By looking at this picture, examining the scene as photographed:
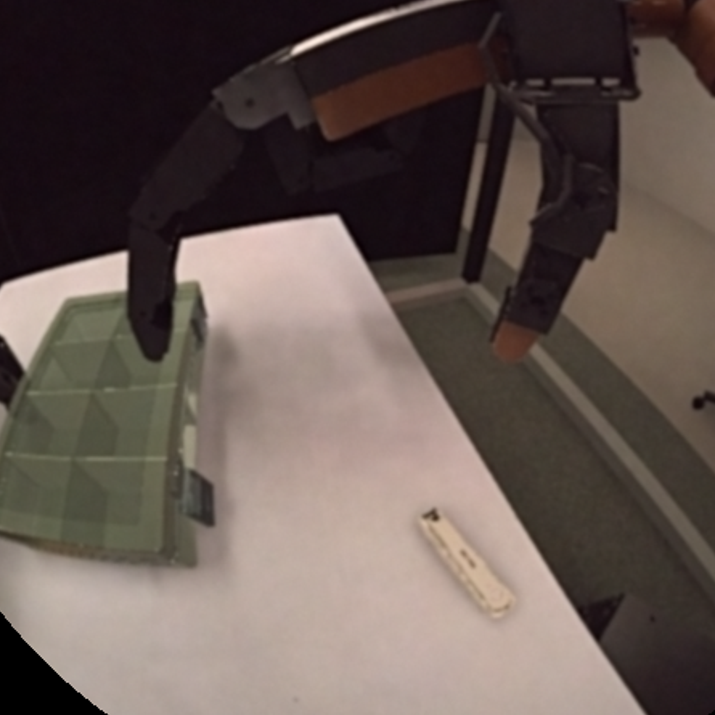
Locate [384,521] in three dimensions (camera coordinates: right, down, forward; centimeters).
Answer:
(1.2, 8.9, 17.9)

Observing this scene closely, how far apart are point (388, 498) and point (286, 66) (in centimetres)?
20.3

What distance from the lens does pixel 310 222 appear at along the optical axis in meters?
0.418

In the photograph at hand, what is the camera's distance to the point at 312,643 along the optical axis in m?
0.133

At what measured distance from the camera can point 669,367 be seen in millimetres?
1061

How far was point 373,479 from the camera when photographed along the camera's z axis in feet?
0.647

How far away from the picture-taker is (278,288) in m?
0.322

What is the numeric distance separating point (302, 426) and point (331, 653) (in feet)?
0.443

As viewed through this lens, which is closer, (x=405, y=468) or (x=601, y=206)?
(x=601, y=206)

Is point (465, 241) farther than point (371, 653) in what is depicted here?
Yes

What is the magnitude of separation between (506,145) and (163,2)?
1137mm

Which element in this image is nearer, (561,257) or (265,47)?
(561,257)

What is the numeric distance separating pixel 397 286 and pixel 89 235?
46.36 inches

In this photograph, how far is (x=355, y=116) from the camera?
0.097 meters

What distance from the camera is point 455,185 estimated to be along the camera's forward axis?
116.7 cm

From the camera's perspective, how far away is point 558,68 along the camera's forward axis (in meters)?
0.063

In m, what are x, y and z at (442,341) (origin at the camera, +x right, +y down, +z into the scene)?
(0.293, -0.053, 1.204)

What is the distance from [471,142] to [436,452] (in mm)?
1220

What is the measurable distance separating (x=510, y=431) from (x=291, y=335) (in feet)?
2.797

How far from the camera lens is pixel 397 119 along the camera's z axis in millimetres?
153

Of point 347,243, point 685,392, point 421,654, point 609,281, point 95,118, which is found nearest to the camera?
point 421,654

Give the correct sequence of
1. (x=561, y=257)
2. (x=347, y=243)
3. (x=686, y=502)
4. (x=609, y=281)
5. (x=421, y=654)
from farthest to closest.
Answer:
(x=609, y=281) → (x=686, y=502) → (x=347, y=243) → (x=421, y=654) → (x=561, y=257)

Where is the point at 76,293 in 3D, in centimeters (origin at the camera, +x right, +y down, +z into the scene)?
(-32.1, -5.3, 31.3)
